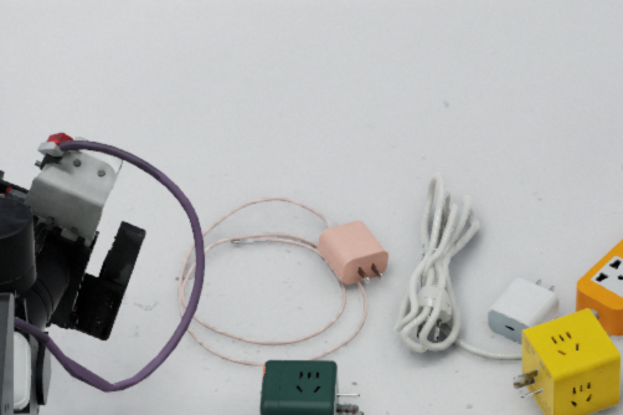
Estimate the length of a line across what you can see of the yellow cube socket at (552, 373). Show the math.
Physical size ~ 9.0 cm
Edges: (513, 387), (617, 350)
Apparent size = sqrt((617 - 513)**2 + (387 - 350)**2) = 110 px
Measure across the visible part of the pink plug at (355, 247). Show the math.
Physical size ~ 4.4 cm
Edges: (331, 268), (373, 234)
Apparent size = sqrt((373 - 331)**2 + (268 - 234)**2) = 54 px
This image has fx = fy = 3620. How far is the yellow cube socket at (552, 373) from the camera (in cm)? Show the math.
Depth = focal length * physical size / apparent size = 3620 * 9.0 / 110 = 296.2 cm
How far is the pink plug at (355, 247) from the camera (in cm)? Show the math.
Depth = focal length * physical size / apparent size = 3620 * 4.4 / 54 = 295.0 cm
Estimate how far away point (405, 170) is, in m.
3.052
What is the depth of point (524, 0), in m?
3.192
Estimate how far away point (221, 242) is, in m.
2.982
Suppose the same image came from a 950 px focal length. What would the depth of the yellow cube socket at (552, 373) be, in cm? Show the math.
Depth = focal length * physical size / apparent size = 950 * 9.0 / 110 = 77.7 cm
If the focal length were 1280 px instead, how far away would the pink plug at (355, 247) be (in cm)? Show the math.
Depth = focal length * physical size / apparent size = 1280 * 4.4 / 54 = 104.3 cm
